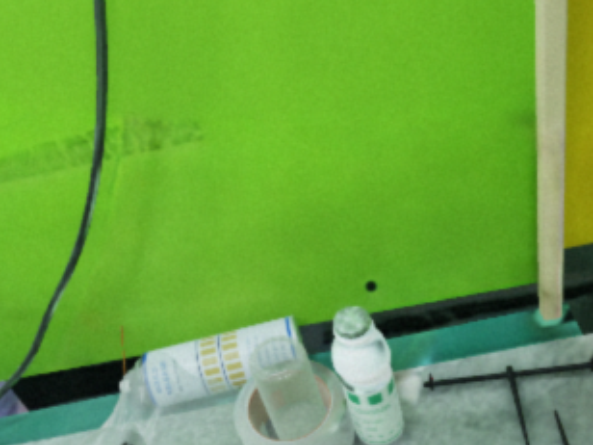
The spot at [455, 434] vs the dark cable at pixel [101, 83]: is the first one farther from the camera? yep
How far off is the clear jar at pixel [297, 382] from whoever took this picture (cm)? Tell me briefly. Around 65.1 cm.
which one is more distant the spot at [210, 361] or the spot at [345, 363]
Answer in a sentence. The spot at [210, 361] is deeper.
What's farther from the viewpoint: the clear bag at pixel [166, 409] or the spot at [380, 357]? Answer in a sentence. I think the clear bag at pixel [166, 409].
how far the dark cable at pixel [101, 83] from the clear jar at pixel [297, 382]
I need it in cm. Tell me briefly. Around 29.6 cm, point to point.
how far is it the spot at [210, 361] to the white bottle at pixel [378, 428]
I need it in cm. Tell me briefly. Approximately 19.0 cm.
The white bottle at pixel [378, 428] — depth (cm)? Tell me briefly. Roughly 67.4 cm from the viewpoint.
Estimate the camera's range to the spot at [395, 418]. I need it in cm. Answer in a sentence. The spot at [395, 418] sits about 67.8 cm away.
